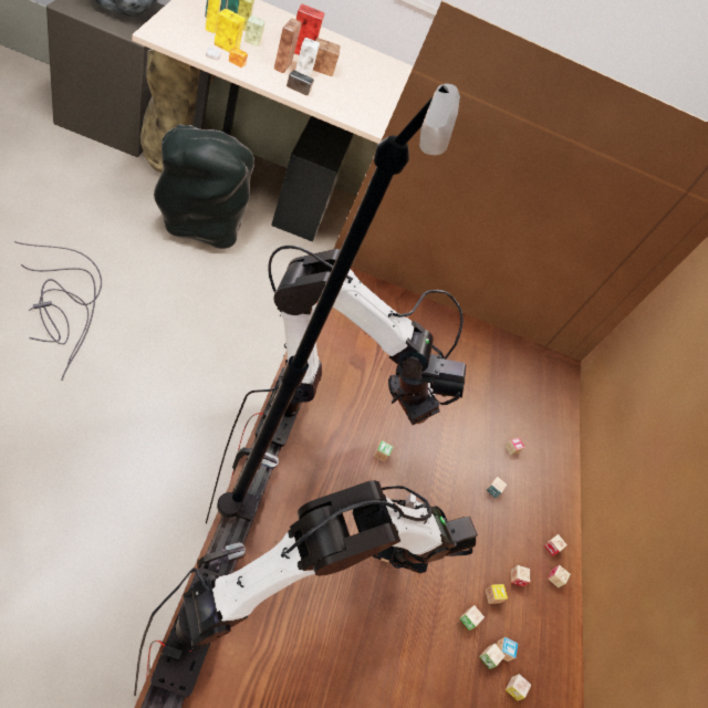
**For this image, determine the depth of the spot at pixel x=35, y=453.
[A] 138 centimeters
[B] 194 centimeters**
B

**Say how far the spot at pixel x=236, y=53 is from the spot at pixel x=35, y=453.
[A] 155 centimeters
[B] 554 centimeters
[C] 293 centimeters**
A

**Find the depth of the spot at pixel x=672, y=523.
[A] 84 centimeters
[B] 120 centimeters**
B

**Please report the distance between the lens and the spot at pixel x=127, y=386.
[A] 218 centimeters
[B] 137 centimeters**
A

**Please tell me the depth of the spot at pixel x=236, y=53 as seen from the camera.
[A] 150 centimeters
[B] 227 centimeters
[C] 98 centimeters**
B

